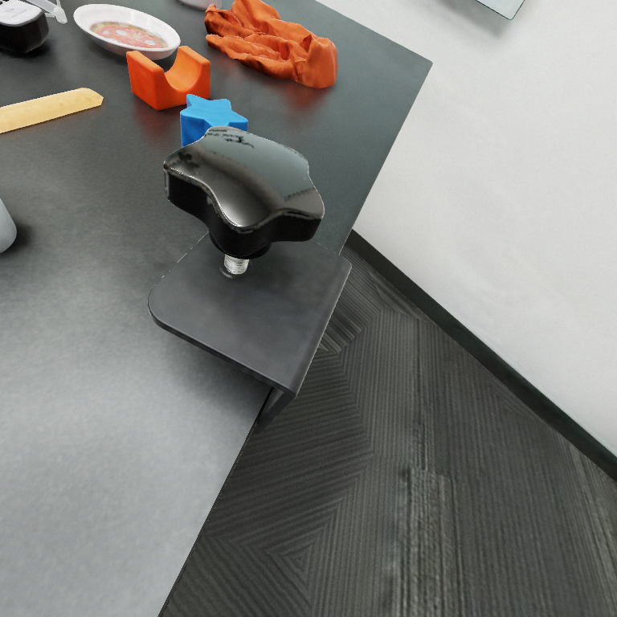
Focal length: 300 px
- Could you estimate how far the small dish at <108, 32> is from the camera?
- 0.287 m
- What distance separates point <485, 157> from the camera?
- 0.926 m
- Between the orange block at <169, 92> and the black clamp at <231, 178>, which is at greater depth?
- the orange block
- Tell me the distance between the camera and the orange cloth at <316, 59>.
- 0.344 m
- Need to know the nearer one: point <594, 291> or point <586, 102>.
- point <586, 102>
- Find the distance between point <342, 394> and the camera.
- 1.069 m
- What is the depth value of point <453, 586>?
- 0.849 m
